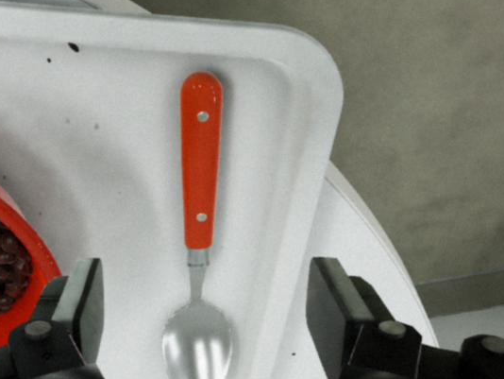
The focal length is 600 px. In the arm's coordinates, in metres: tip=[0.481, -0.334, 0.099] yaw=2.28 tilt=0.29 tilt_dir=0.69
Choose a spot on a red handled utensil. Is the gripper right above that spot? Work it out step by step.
Red handled utensil: at (194, 329)
Going straight down, the gripper lands at: (199, 127)
Offset right in the picture: about 0.000 m
Offset up in the picture: about -0.132 m
Picture right, in the arm's axes = (cos(yaw), sin(yaw)) = (cos(2.28), sin(2.28)) = (-0.651, 0.759)
Picture up, in the arm's axes = (-sin(yaw), cos(yaw)) = (-0.759, -0.651)
Move = offset right * picture right + offset up * picture up = 0.000 * (-0.651, 0.759) + (-0.132) * (-0.759, -0.651) = (0.100, 0.086) m
Target = tip + move = (0.481, -0.334) + (0.100, 0.086) = (0.581, -0.248) m
Length of the move = sqrt(0.100^2 + 0.086^2) = 0.132 m
Lined up (within 0.02 m)? 0.132 >= 0.02, so no
